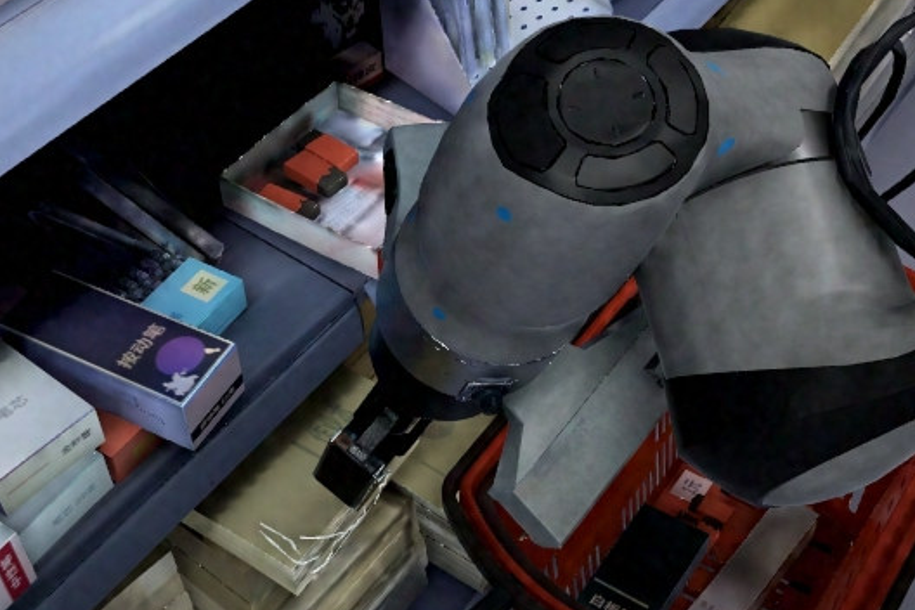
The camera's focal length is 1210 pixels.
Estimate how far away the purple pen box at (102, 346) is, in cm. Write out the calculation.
Actual size ≈ 13.8 cm
Edge pixels: (14, 307), (232, 405)
Size in the image = √((232 − 14)² + (405 − 307)²) = 239 px
Depth = focal length × actual size ÷ size in the image = 1210 × 13.8 ÷ 239 = 69.9 cm
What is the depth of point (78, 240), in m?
0.799
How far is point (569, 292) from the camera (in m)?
0.431
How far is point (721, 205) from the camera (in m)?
0.440
